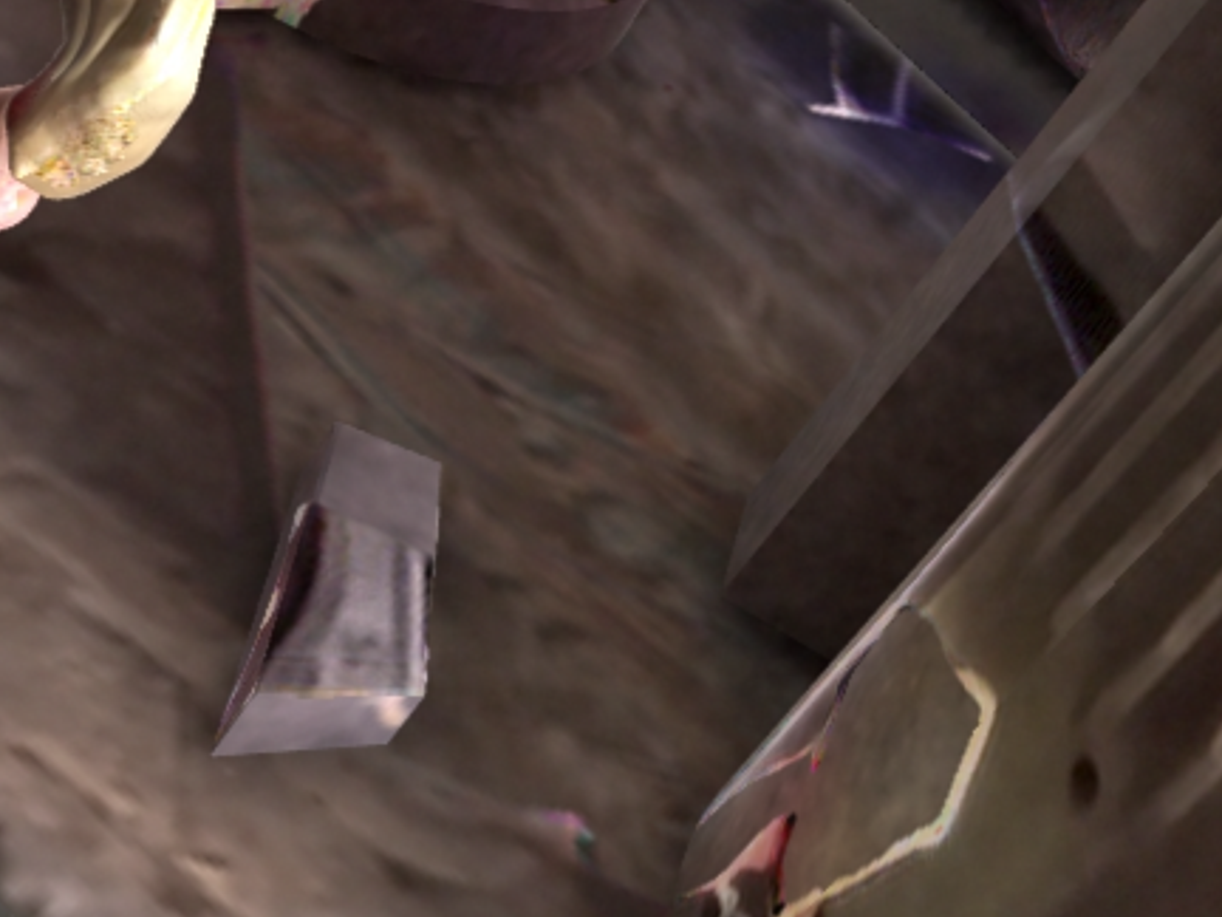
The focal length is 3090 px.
A grasp on the small grey metal wedge at 287,691 requires a jaw opening of about 1.9 cm.
